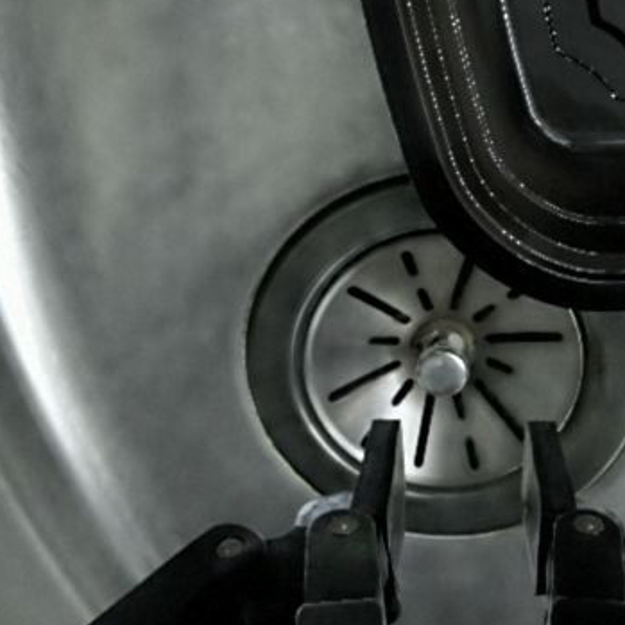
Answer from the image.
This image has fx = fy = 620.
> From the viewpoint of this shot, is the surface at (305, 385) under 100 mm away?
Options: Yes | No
No
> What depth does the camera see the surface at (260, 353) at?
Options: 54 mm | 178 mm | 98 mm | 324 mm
178 mm
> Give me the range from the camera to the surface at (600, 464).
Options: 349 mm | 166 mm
166 mm
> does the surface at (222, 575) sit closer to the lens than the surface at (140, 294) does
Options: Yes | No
Yes
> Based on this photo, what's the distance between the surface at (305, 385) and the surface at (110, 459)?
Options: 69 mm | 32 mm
69 mm
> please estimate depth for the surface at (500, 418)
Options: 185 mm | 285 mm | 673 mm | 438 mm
185 mm
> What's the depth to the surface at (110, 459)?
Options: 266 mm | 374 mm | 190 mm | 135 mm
190 mm
